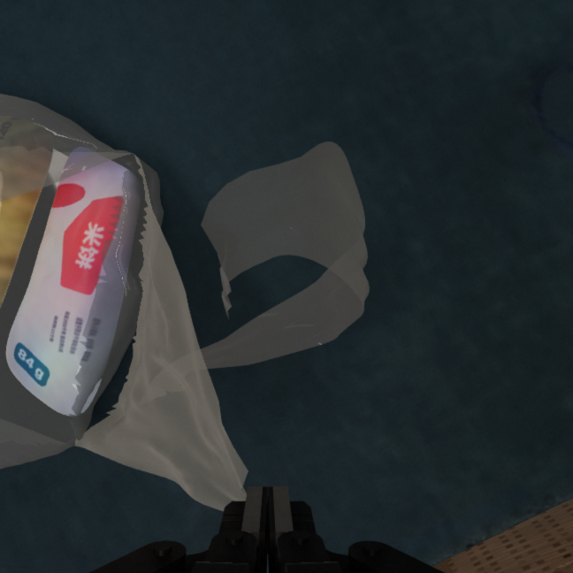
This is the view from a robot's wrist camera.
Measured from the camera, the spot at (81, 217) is 40.1 cm away.
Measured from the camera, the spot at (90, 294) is 39.6 cm away.
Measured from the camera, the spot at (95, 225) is 39.7 cm away.
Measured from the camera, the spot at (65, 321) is 39.4 cm away.
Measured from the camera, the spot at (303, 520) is 18.1 cm away.
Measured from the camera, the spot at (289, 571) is 13.1 cm away.
